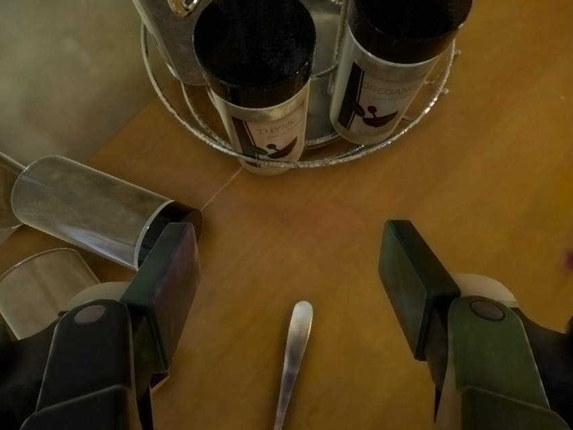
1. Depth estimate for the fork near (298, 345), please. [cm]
Its depth is about 19.1 centimeters.
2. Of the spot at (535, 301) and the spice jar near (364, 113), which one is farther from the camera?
The spot at (535, 301) sits farther back.
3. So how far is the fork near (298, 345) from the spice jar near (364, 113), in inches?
Somewhere around 5.1 inches.
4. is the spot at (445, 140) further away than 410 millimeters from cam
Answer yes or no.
no
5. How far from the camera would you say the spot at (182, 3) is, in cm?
Looks like 7.5 centimeters.
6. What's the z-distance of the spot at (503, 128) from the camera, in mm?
I'd say 226 millimeters.
